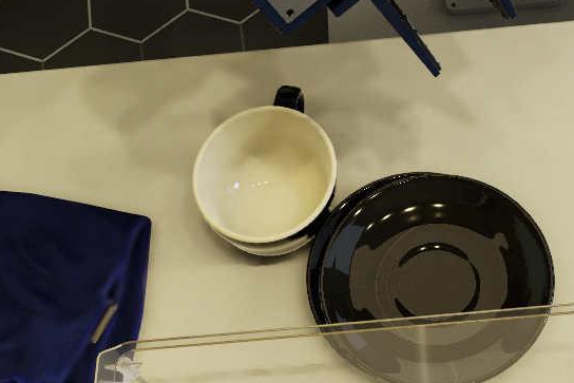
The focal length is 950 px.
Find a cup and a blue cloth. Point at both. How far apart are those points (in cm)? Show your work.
Cup: pixel (252, 192), depth ≈ 71.8 cm
Blue cloth: pixel (36, 284), depth ≈ 70.6 cm
Difference in the image plane ≈ 17.3 cm
Depth difference = 71.8 − 70.6 = 1.2 cm
Distance = √(difference in the image plane² + depth difference²) = √(17.3² + 1.2²) = 17.3 cm
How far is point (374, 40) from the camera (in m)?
0.771
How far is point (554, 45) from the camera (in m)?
0.749
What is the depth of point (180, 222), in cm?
72.6
